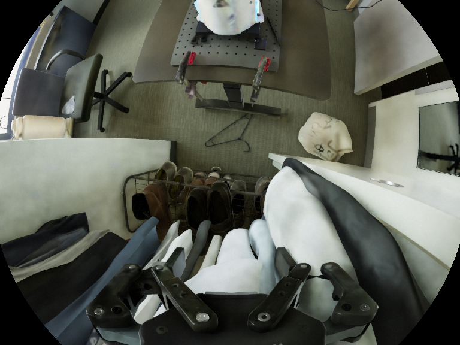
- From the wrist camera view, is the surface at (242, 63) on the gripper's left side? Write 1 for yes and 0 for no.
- 0
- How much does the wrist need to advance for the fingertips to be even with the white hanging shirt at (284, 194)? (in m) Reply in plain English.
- Looking down the gripper's axis, the fingertips are behind the white hanging shirt at (284, 194) by 0.060 meters.
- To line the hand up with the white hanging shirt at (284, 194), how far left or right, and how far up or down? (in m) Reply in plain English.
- Getting the TCP in line with the white hanging shirt at (284, 194) takes 0.073 meters right and 0.051 meters up.
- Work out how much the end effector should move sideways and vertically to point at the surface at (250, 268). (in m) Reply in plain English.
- In the plane perpendicular to the gripper's axis, the tool must move to align with the surface at (250, 268) by 0.022 meters right and 0.029 meters down.
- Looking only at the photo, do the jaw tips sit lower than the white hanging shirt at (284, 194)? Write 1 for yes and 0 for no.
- 1.
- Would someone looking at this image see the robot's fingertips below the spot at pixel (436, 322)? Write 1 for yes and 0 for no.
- 0.
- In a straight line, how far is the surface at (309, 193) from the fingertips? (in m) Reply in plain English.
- The surface at (309, 193) sits 0.122 meters from the gripper's fingertips.
